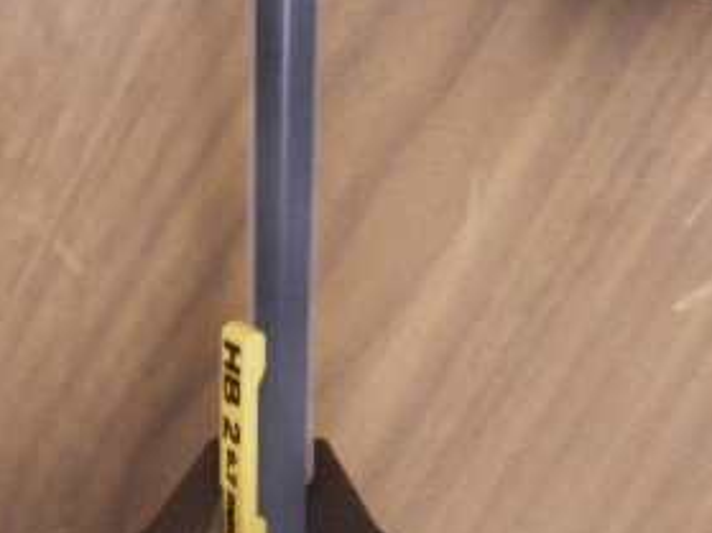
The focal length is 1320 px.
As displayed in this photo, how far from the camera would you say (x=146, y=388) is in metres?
0.26

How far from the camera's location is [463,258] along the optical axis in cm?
25.5

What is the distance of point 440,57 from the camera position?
0.24 meters

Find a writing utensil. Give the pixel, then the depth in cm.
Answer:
(279, 159), 13.2 cm

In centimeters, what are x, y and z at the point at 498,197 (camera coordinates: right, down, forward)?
(2.7, -1.3, 25.1)

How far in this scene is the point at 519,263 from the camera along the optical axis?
25.7 centimetres

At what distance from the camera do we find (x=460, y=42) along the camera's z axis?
0.24 m

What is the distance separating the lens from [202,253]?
0.25 m

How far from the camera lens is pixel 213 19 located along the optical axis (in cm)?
23.1

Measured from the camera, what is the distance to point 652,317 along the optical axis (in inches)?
10.49

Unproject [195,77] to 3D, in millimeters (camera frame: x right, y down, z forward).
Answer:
(-28, -33, 234)
